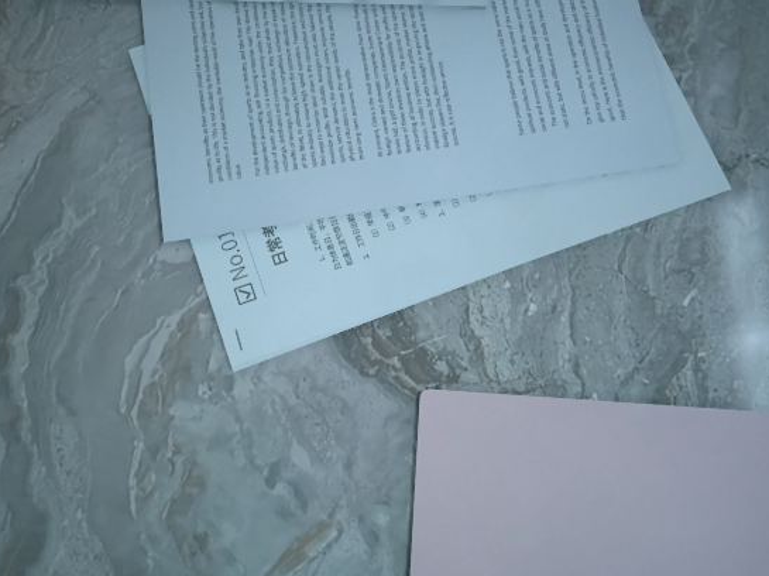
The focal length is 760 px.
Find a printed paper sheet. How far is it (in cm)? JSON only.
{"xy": [308, 81], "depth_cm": 45.1}
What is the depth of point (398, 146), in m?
0.44
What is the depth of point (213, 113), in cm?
44.9
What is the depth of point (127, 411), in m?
0.41
